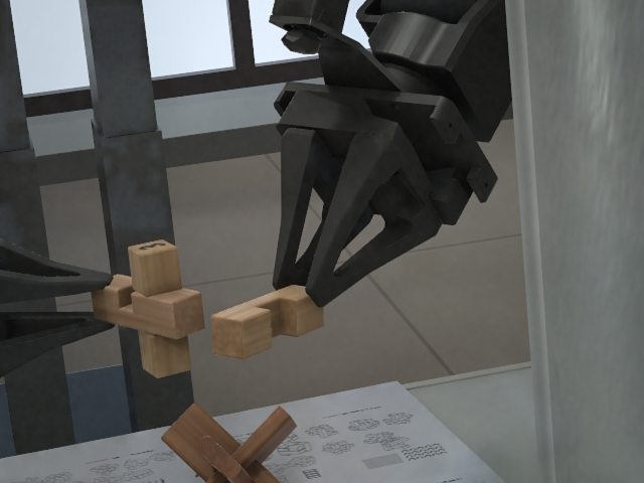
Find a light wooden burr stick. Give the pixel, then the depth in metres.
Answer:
[246,335], 0.856 metres

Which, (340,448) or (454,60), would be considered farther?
(340,448)

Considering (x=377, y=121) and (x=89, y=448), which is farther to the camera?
(x=89, y=448)

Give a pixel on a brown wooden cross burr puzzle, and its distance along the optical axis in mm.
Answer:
(216, 452), 1021 mm

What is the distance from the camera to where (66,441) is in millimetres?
1459

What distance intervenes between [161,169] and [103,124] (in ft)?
0.181

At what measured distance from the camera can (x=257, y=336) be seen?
2.832ft

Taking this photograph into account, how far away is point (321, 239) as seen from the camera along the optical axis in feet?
2.929

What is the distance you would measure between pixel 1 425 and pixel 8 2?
2.458ft

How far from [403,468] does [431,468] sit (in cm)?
1.7

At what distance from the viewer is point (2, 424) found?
2.015 meters

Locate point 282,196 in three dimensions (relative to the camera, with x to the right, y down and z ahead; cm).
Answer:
(-1.9, -2.1, 91.4)

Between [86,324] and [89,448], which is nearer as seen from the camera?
[86,324]

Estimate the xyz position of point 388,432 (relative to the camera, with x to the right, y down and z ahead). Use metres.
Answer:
(0.041, 0.118, 1.186)

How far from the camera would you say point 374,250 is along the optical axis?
2.997 ft

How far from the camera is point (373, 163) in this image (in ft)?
2.913

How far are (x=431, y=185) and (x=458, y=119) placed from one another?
40 millimetres

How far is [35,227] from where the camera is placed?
4.629 ft

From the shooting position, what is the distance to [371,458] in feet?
3.770
